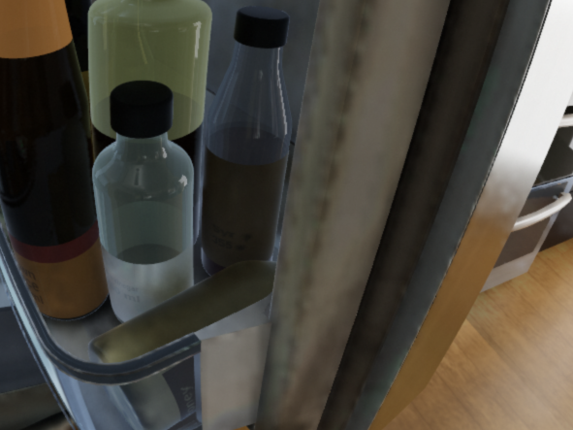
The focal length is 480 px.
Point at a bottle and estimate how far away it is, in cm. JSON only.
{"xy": [240, 187], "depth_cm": 27.8}
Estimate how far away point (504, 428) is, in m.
1.21
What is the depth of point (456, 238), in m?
0.17
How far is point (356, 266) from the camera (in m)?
0.18
